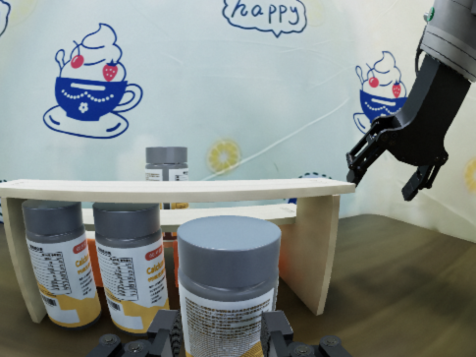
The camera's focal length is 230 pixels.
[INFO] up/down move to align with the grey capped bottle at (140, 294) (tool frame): Down: 2.4 cm.
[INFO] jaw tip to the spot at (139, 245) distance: 8.2 cm.
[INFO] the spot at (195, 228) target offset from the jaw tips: Left: 1.3 cm, then up: 3.7 cm, then forward: 2.8 cm.
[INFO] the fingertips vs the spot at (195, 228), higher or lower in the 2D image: Lower.
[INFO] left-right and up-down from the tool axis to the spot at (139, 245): Left: 5.5 cm, then up: 1.6 cm.
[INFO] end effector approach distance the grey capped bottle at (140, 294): 6.0 cm.
